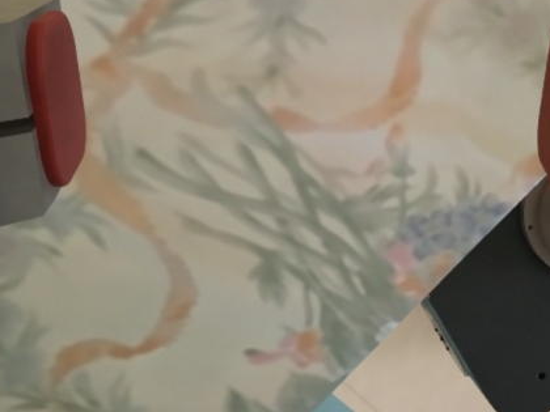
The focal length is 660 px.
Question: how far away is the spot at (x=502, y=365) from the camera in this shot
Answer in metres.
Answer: The camera is 0.881 m from the spot at (x=502, y=365).

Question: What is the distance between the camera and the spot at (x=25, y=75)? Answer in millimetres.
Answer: 114 mm, roughly.

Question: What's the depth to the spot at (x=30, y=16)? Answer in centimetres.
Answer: The depth is 11.8 cm.

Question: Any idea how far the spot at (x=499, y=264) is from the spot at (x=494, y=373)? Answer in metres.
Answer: Best guess: 0.157 m.

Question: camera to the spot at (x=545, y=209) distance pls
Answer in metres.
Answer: 0.797 m.

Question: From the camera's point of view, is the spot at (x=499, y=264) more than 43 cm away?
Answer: Yes.

